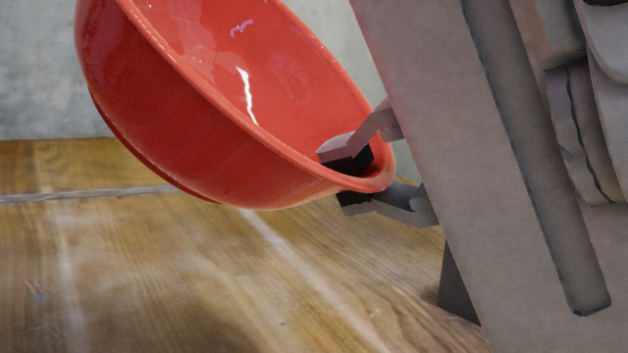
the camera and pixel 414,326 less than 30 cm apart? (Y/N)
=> N
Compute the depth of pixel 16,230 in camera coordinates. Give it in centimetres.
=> 57.3 cm
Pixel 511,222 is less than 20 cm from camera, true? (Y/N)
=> N
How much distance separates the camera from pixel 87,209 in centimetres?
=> 63.3 cm
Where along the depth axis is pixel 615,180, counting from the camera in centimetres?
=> 22.4 cm
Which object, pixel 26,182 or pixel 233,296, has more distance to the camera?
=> Pixel 26,182
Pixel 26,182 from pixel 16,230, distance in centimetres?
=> 13.2 cm
